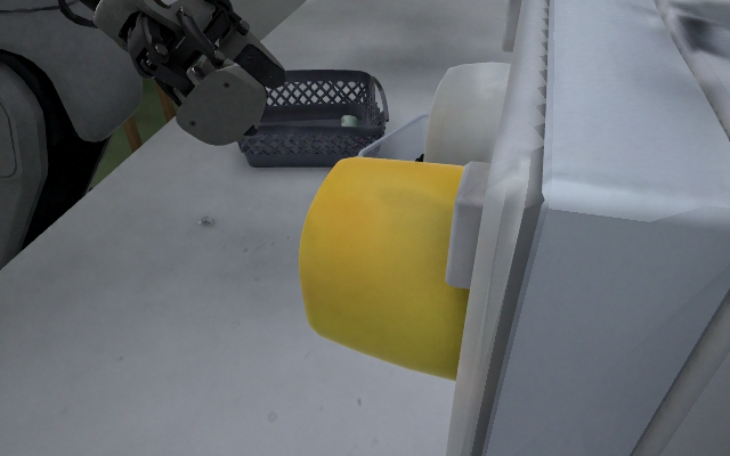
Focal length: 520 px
Prompt: What's the camera-distance offset of the surface at <411, 31> beyond the dark plastic basket at <309, 145>, in centimetres? Return JSON.
Response: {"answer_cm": 40.3}

Prompt: Measure how far the surface at <568, 204> and the dark plastic basket at <309, 145> are from each other. (Unit: centimetres) Return JSON.
Response: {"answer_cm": 58.0}

Prompt: Give me the depth of the surface at <346, 110>. (Unit: centimetres) Return JSON.
Response: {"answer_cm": 74.5}

Prompt: Work out how far the surface at <568, 204> is from the camera's viewpoint. (Unit: centimetres) Return JSON.
Response: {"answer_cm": 6.4}

Prompt: Give the depth of the surface at <479, 320> relative to the camera. (Unit: centimetres) Return JSON.
Response: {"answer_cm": 7.9}

Prompt: In terms of distance to the camera, which is greater: the surface at <2, 447> or the surface at <404, 177>? Return JSON.
Response: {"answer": "surface at <2, 447>"}

Prompt: What distance is there between the surface at <404, 177> and the surface at <411, 31>, in centimetres? Return JSON.
Response: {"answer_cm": 99.3}

